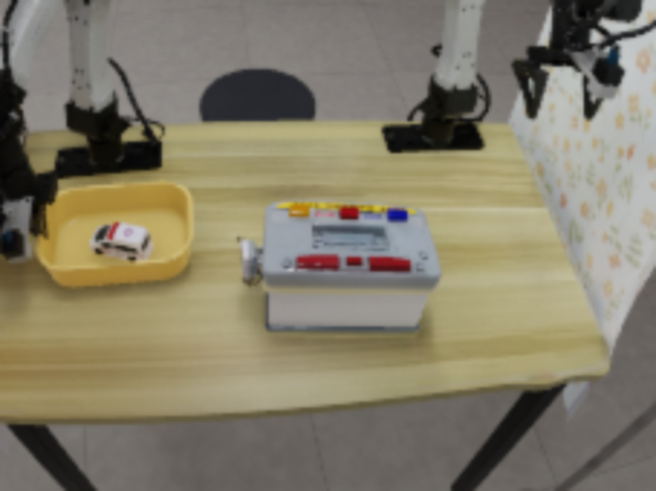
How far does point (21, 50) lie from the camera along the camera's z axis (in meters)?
0.73

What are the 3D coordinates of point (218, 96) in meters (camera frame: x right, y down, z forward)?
(-0.305, -0.405, 1.683)

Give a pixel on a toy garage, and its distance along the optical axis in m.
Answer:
[368,290], 0.820 m

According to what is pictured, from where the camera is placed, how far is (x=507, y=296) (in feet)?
3.24

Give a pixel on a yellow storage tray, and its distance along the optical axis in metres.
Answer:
[79,223], 0.999 metres

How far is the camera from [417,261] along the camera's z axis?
0.82m

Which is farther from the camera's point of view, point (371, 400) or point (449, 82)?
point (449, 82)

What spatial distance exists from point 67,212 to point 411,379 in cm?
61.1

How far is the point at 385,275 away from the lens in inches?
31.50

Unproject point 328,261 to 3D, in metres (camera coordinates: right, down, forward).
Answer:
(0.000, 0.020, 0.789)

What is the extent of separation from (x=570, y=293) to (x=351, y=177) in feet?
1.43

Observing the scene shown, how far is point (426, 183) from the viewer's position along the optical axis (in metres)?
1.14

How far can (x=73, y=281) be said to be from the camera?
90.4 centimetres

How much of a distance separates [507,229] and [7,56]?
84.1 cm

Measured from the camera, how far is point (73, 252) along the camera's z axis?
96.2cm

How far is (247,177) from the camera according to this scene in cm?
110.3

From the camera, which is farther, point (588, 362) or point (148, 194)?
point (148, 194)

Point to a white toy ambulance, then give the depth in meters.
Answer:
(140,241), 0.931 meters

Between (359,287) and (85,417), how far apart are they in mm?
414

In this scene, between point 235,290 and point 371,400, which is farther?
point 235,290
